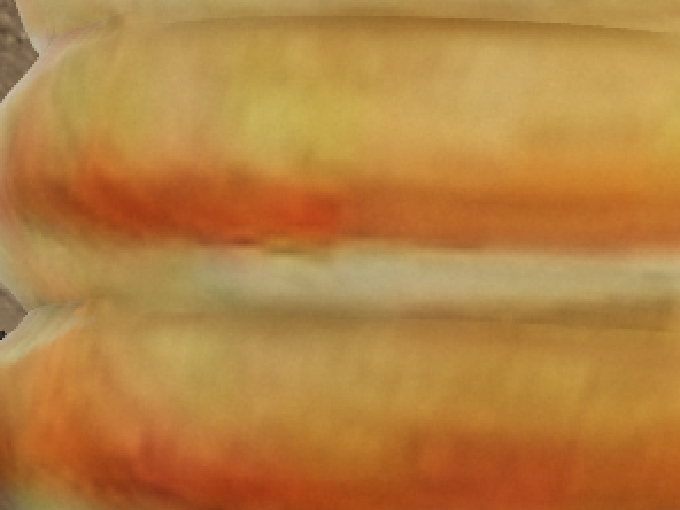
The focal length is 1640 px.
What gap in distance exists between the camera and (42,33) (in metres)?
0.12

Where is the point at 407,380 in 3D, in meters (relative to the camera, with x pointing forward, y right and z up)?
(0.097, 0.004, -0.007)

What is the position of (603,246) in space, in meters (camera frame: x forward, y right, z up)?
(0.098, 0.016, 0.000)

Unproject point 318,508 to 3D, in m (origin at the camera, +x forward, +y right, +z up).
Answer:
(0.096, -0.001, -0.015)

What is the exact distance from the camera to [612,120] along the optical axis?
9.9cm

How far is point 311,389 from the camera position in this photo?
97mm

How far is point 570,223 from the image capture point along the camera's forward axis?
9.7 centimetres

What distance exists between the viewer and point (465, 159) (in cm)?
9.7

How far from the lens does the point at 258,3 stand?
0.10 meters

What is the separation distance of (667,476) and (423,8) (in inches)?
1.27

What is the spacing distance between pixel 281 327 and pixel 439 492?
0.01 meters

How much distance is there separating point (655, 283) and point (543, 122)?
0.47 inches

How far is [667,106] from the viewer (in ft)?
0.33

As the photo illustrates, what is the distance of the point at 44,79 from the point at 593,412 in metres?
0.04

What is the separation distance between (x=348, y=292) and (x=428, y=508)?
0.01 m

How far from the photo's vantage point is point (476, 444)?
0.10 metres

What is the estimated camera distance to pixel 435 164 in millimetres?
97
